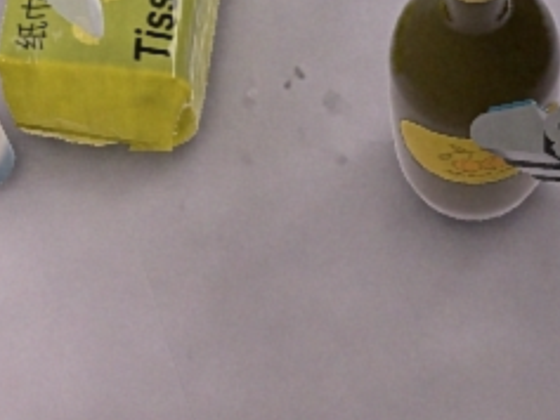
Tell me if the olive green glass bottle at pixel (485, 41) is beyond 200 cm from the camera. Return JSON.
Answer:
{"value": false}
Give me the range from the camera to the spot at (31, 199). Measure in cm. Return JSON.
Answer:
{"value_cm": 116.8}
Depth to the spot at (506, 319), please. Measure in cm. Return JSON.
Answer:
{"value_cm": 112.2}
Say the depth of the spot at (417, 239). Measure in cm. Return JSON.
Answer:
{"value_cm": 114.2}
Estimate the camera's range to the spot at (433, 222). Measure in cm. Return JSON.
Answer:
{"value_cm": 114.5}
